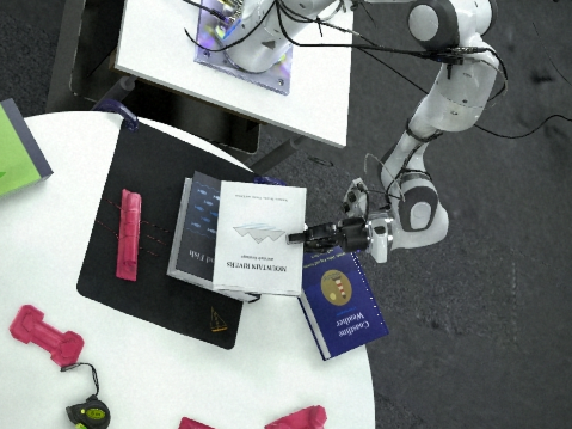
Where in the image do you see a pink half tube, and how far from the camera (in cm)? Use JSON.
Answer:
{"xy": [134, 208], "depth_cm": 236.6}

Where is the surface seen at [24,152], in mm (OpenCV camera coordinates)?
(-527, -125, 2261)

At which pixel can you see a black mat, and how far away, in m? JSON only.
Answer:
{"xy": [135, 169], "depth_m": 2.432}

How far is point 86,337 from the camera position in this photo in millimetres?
2251

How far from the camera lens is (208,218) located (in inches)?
95.68

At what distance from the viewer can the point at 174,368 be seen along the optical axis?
233.0cm

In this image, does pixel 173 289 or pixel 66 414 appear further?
pixel 173 289

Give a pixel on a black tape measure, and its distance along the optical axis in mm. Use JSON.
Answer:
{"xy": [98, 412], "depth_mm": 2172}

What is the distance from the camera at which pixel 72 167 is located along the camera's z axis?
2355 millimetres

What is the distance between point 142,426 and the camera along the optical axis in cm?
225.3

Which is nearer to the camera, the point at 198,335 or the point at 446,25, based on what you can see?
the point at 446,25

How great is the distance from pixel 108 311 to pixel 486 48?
3.013ft

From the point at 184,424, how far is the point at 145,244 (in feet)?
1.274

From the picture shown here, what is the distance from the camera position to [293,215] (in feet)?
7.816

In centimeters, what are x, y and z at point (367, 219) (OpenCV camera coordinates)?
(17.1, 1.0, 235.4)

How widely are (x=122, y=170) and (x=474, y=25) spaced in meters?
0.805

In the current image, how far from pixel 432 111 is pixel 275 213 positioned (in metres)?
0.404

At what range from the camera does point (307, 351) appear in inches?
98.99

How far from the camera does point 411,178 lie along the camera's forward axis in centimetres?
234.2

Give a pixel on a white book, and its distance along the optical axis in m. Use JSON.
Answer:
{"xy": [239, 236], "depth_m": 2.356}
